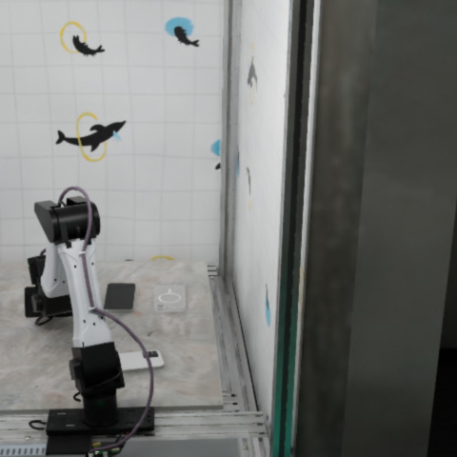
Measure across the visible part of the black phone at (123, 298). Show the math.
Actual span: about 7.2 cm
Edge pixels: (104, 298), (134, 298)
Apparent span = 134 - 104 = 30 px
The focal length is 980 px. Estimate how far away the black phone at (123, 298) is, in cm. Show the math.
Distance = focal length * actual span / apparent span = 980 * 7.2 / 30 = 235.2 cm
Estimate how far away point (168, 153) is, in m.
2.50
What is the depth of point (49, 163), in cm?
248.0
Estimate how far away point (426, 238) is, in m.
2.04
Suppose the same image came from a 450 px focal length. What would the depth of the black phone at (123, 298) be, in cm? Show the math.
Distance = focal length * actual span / apparent span = 450 * 7.2 / 30 = 108.0 cm
